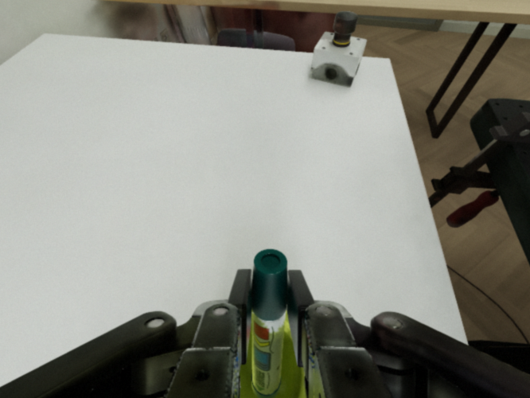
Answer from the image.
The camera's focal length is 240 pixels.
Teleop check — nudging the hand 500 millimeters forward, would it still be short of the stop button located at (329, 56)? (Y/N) N.
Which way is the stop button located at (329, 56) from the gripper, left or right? Right.
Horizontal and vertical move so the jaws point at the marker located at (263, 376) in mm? Left 3 millimeters, then down 59 millimeters.
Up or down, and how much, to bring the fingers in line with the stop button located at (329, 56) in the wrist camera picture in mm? Up 272 millimeters.
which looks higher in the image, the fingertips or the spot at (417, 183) The spot at (417, 183).
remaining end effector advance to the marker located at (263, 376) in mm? 17 millimeters.
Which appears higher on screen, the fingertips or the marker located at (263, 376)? The fingertips.
